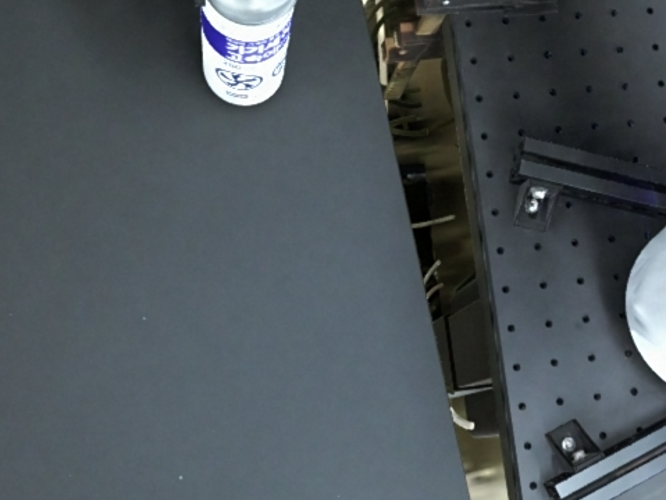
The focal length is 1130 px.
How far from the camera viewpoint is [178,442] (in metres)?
0.835

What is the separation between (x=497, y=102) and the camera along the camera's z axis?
88.2 cm

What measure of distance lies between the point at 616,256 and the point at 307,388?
26.0cm

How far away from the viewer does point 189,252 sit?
0.861 metres

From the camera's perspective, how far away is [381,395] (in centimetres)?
85.5

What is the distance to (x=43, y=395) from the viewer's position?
832mm

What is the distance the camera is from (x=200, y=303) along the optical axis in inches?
33.65

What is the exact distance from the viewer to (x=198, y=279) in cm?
85.8

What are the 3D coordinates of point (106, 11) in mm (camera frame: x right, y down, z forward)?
(-170, -179, 887)

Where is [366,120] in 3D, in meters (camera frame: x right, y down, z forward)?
(0.027, -0.101, 0.892)

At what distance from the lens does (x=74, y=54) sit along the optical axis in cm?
87.9

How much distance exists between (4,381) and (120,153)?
0.188 m

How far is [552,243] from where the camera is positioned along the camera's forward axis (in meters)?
0.868

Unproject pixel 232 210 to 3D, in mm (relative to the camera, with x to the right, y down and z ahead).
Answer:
(-75, -29, 870)

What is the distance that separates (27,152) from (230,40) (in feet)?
0.671
